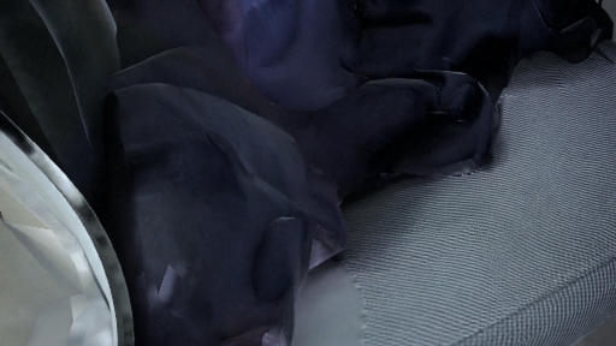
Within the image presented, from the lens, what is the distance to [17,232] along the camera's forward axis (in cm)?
58.3

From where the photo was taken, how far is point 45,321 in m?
0.61

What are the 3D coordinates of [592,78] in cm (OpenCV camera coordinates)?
(17.8, -5.9, 91.6)

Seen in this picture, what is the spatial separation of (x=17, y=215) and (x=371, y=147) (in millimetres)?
316

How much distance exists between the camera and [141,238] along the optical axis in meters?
0.69

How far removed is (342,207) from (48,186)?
30.5 cm

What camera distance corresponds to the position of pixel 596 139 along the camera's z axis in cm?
86.8

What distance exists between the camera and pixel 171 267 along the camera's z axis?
688 mm

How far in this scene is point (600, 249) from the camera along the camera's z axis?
80.1 centimetres

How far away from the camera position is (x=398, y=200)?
0.82 meters

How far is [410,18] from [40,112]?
283 millimetres

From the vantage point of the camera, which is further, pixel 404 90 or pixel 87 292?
pixel 404 90

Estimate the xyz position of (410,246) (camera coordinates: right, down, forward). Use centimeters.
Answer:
(5.6, 4.0, 79.3)

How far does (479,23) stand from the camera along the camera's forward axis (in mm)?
890

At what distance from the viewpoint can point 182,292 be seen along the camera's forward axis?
69.0 centimetres

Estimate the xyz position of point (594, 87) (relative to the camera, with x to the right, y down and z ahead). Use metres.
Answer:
(0.178, -0.053, 0.910)

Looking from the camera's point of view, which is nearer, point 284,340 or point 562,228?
point 284,340

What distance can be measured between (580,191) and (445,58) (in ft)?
0.39

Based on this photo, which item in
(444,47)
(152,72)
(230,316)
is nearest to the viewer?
(230,316)

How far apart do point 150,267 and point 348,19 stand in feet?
0.87

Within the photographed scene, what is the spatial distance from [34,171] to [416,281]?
0.29 metres

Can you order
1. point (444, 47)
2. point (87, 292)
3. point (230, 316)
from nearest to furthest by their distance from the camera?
point (87, 292) < point (230, 316) < point (444, 47)
